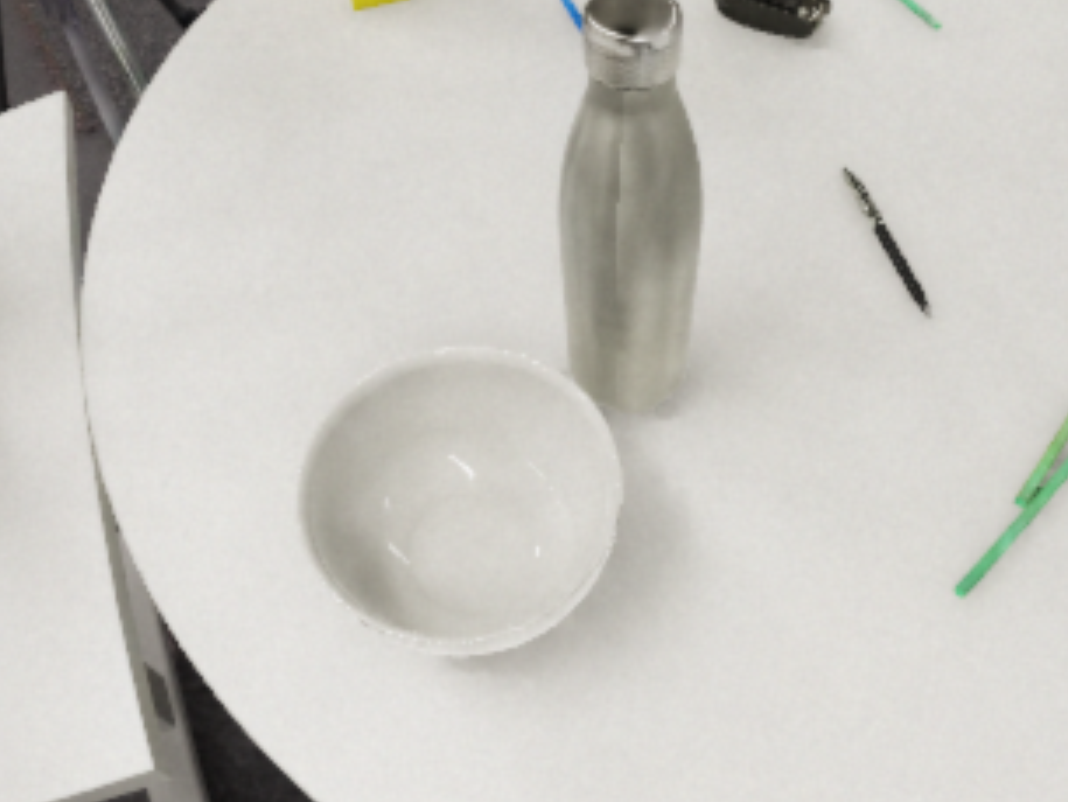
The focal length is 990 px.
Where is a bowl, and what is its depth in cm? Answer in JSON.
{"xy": [484, 502], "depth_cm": 51.6}
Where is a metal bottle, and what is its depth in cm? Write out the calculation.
Position in the image: (614, 281)
Opposite edges: (561, 243), (700, 243)
Size in pixels = 700 - 561 = 139 px
Physical size ≈ 6.4 cm
Distance from the camera = focal length * physical size / size in pixels = 990 * 6.4 / 139 = 45.6 cm
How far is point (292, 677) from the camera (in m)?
0.46
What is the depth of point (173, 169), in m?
0.68
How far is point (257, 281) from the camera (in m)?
0.61
